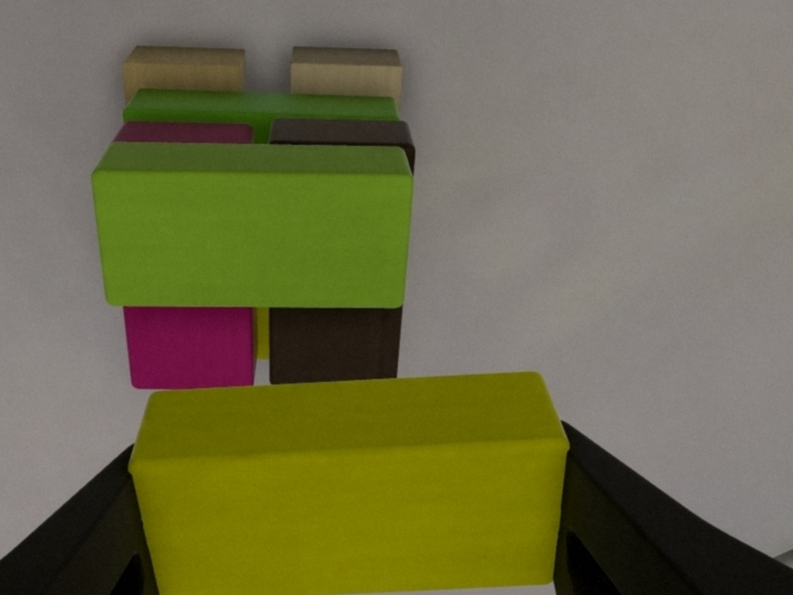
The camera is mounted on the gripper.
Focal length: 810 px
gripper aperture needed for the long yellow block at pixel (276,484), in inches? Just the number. 1.1
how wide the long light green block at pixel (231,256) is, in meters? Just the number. 0.030
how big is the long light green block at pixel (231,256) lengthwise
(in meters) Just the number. 0.054
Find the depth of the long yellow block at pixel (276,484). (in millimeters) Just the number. 101
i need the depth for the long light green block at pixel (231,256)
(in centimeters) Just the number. 14.4
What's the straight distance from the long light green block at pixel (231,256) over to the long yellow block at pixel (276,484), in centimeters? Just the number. 5.3
